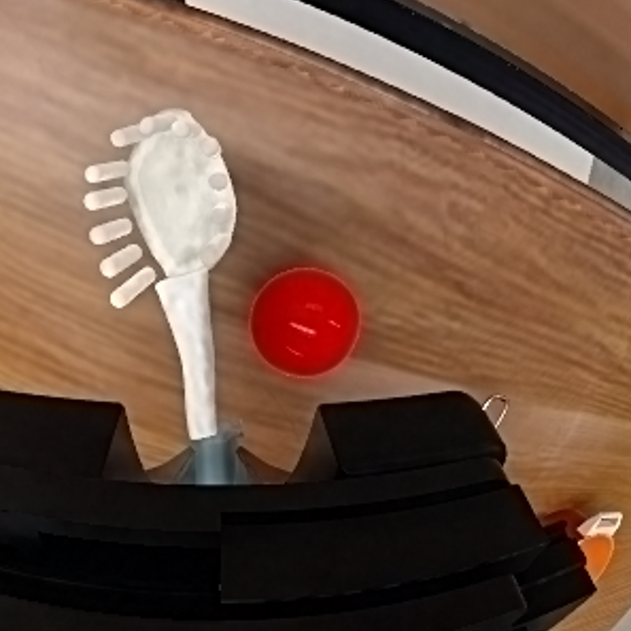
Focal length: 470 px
Determine whether the surface at (15, 245) is positioned at a distance of less than 12 inches from the camera. Yes
Please report the distance between the lens and the pasta server located at (194, 205). No need to be exact. ~5 inches
What's farther from the viewpoint: the red ball located at (311, 317) or the surface at (383, 143)? The surface at (383, 143)
Say the depth of the surface at (466, 343). No need to be exact. ~10 inches
